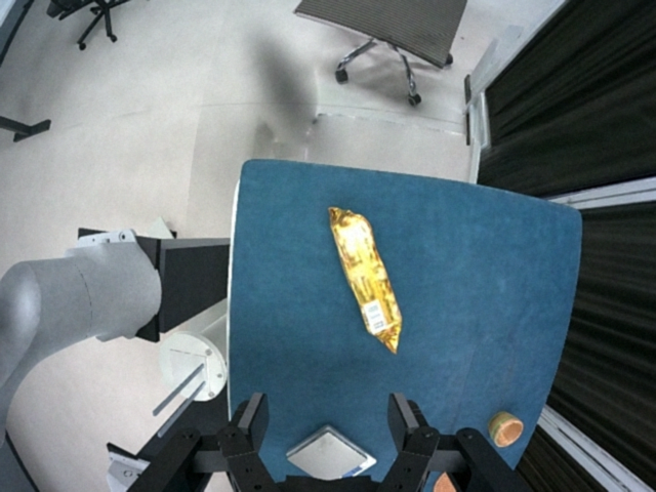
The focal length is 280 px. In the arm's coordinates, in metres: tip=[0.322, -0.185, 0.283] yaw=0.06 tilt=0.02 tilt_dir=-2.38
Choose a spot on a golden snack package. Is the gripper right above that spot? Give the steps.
Golden snack package: at (355, 267)
Going straight down, the gripper lands at: (331, 307)
Gap right in the picture ≈ 0.028 m
Gap up in the picture ≈ 0.063 m
Picture right, in the arm's axes = (cos(yaw), sin(yaw)) = (cos(0.06), sin(0.06)) = (0.998, 0.060)
Picture up, in the arm's axes = (-sin(yaw), cos(yaw)) = (-0.060, 0.998)
Move = gap right × picture right + gap up × picture up = 0.028 × (0.998, 0.060) + 0.063 × (-0.060, 0.998) = (0.024, 0.065) m
New position = tip + move = (0.322, -0.185) + (0.024, 0.065) = (0.346, -0.120) m
Length of the move = √(0.024² + 0.065²) = 0.069 m
Lined up (within 0.02 m)? 0.069 ≥ 0.02, so no
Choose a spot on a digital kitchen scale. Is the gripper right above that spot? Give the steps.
Digital kitchen scale: at (342, 459)
Going straight down, the gripper lands at: (331, 307)
Gap right in the picture ≈ 0.021 m
Gap up in the picture ≈ -0.268 m
Picture right, in the arm's axes = (cos(yaw), sin(yaw)) = (cos(0.06), sin(0.06)) = (0.998, 0.060)
Picture up, in the arm's axes = (-sin(yaw), cos(yaw)) = (-0.060, 0.998)
Move = gap right × picture right + gap up × picture up = 0.021 × (0.998, 0.060) + (-0.268) × (-0.060, 0.998) = (0.037, -0.266) m
New position = tip + move = (0.322, -0.185) + (0.037, -0.266) = (0.359, -0.451) m
Length of the move = √(0.037² + (-0.266)²) = 0.269 m
Lined up (within 0.02 m)? 0.269 ≥ 0.02, so no
